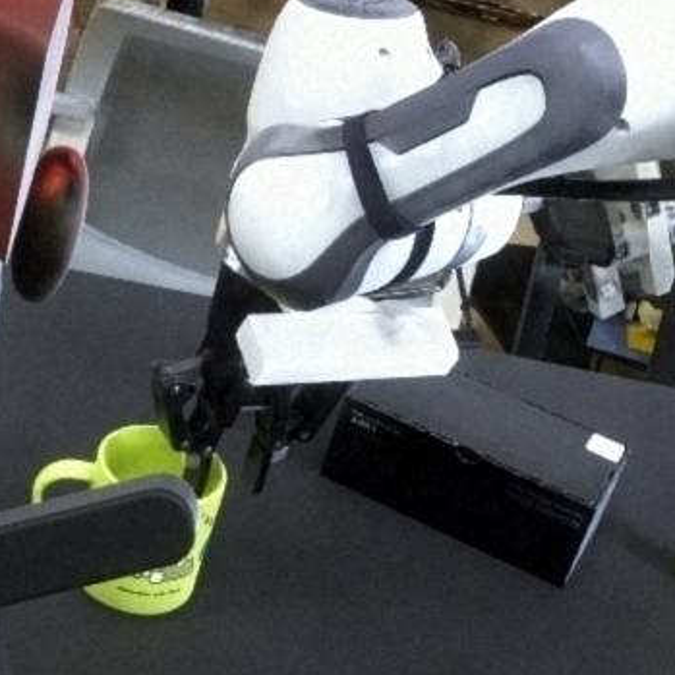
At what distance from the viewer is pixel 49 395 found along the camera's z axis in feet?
4.984

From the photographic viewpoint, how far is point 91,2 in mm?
2627

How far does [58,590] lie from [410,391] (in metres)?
0.796

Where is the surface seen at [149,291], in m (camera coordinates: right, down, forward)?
(-0.155, -0.038, 1.682)

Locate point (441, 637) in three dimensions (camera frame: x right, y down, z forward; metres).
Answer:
(0.072, 0.208, 1.407)

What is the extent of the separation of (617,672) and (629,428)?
323 millimetres

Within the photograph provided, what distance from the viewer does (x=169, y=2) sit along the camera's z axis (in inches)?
102.47

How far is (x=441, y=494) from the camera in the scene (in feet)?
4.904

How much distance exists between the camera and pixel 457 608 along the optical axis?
4.720 feet

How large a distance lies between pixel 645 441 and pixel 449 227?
2.083ft

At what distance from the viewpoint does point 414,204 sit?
3.334 feet

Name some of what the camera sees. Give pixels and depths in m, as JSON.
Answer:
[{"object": "black box", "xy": [559, 528], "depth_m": 1.470}]

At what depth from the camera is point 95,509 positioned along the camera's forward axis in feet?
2.406

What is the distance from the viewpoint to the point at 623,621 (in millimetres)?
1479
